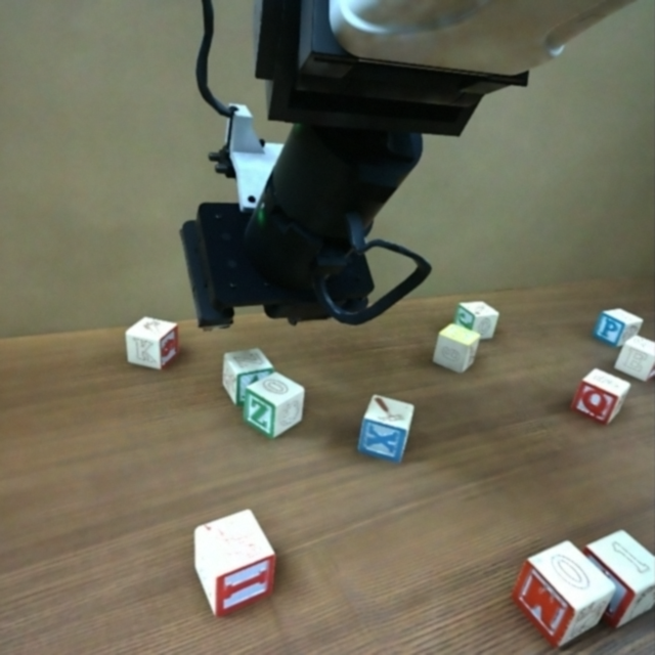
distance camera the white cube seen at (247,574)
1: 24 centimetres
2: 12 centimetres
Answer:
1
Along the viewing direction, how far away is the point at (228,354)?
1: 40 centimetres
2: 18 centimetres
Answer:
1
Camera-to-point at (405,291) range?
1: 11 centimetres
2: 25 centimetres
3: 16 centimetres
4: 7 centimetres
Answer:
2
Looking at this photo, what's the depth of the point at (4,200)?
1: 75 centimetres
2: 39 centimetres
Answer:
2
